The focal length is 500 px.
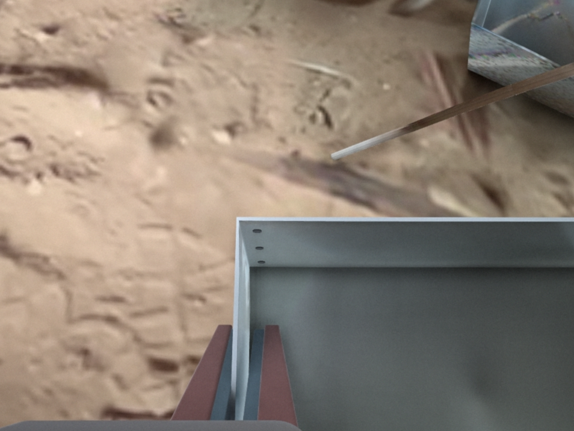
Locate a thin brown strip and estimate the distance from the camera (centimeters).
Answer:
(498,94), 20.5 centimeters

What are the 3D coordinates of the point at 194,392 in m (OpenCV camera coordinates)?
(-0.021, 0.039, 0.111)

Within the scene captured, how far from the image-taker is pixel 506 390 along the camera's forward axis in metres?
0.163

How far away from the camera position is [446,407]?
16.1 centimetres

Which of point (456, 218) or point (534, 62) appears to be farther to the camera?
point (534, 62)

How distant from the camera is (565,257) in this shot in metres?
0.165

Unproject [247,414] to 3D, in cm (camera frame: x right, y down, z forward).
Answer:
(-0.8, 4.1, 10.4)

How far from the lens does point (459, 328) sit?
0.557ft

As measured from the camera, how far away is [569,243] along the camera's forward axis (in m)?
0.150

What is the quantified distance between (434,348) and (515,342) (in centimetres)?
2.7

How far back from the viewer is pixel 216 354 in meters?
0.130

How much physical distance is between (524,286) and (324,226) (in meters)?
0.085

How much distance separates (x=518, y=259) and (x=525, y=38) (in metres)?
0.164

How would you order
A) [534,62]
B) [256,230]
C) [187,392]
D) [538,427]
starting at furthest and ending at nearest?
1. [534,62]
2. [538,427]
3. [256,230]
4. [187,392]

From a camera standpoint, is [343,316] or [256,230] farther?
[343,316]

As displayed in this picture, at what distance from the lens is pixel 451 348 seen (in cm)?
16.8

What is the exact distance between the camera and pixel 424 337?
0.553ft
